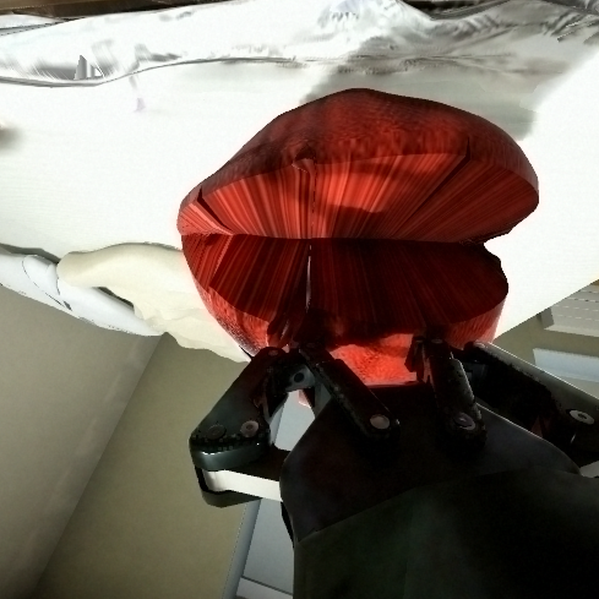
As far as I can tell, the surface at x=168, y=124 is 16 in from the camera.
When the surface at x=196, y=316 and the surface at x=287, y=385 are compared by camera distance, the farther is the surface at x=196, y=316.
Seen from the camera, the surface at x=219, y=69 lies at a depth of 14 in.
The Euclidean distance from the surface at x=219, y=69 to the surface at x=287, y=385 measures 17 in.
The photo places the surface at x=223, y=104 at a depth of 15 in.
